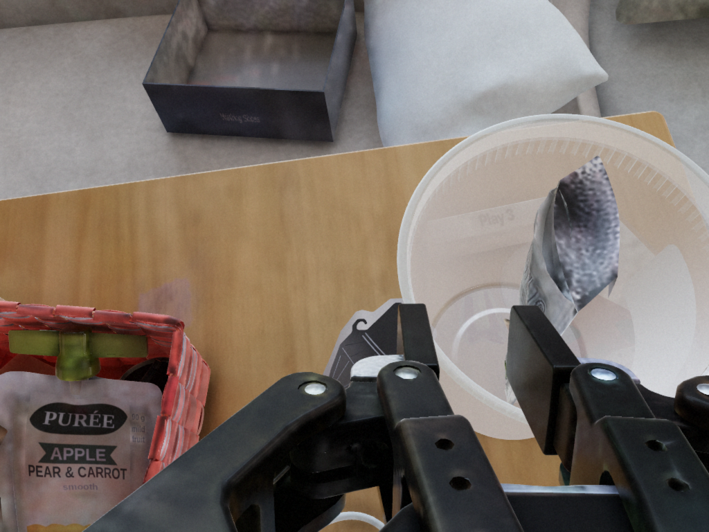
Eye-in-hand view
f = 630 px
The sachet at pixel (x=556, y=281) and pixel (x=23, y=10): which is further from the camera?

pixel (x=23, y=10)

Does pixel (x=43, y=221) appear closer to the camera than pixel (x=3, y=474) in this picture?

nope

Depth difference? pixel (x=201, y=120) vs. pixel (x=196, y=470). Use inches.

38.6 inches

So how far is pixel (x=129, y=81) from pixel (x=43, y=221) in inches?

35.2 inches

